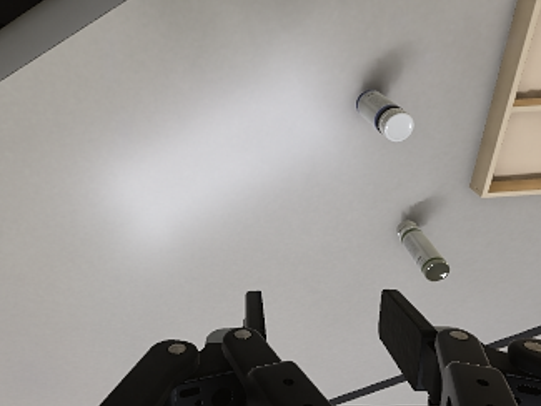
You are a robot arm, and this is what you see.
| sensor-to-spot at pixel 347,370 distance (m) | 0.55 |
| farther from camera (the spot at pixel 516,192 vs the spot at pixel 328,328) | spot at pixel 328,328 |
| closer to camera (the spot at pixel 468,360 vs the spot at pixel 428,245) | spot at pixel 468,360 |
| the spot at pixel 327,172 distance from lens (m) | 0.41 |
| 3D distance between the spot at pixel 468,360 and the spot at pixel 328,328 (m) | 0.42 |
| the spot at pixel 312,90 depth from viewpoint (m) | 0.37 |
